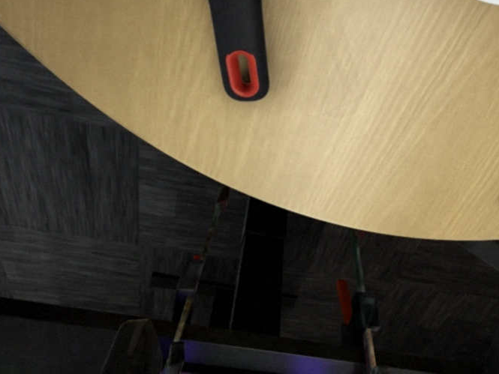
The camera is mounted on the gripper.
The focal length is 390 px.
Check the distance from my fingertips to the spot at pixel (469, 139).
1) 7.8 cm 2) 4.1 cm 3) 27.6 cm 4) 14.6 cm

3)

Check the distance from my fingertips to the spot at pixel (431, 11).
1) 13.4 cm 2) 74.0 cm 3) 41.9 cm 4) 23.7 cm

4)

Check the distance from my fingertips to the spot at pixel (211, 91).
1) 38.0 cm 2) 23.7 cm

2)

